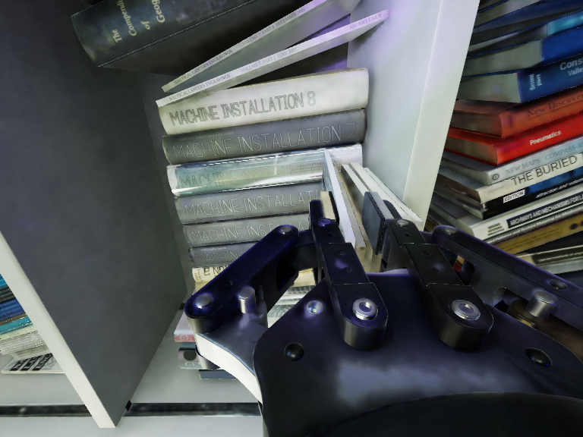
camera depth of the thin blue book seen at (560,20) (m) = 0.259
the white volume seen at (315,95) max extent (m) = 0.251
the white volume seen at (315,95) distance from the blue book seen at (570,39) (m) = 0.258
